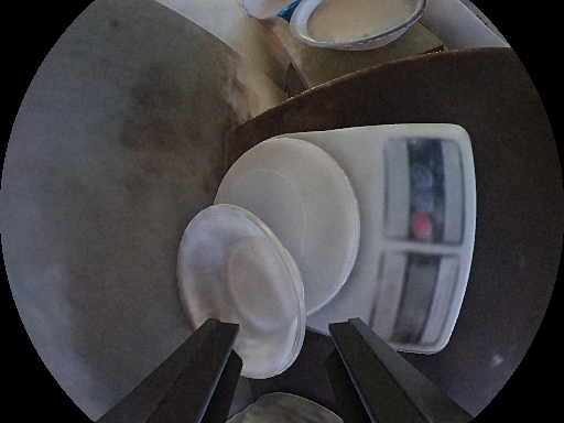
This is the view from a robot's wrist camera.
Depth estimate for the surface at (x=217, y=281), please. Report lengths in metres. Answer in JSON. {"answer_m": 0.161}
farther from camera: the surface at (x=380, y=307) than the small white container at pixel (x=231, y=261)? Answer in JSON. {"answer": false}
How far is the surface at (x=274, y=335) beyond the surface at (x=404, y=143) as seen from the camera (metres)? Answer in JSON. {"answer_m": 0.023}
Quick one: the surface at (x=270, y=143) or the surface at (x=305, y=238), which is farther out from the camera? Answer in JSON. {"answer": "surface at (x=270, y=143)"}
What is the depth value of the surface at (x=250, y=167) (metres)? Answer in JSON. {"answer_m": 0.156}
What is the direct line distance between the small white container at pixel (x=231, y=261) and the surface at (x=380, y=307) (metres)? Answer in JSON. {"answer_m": 0.119}
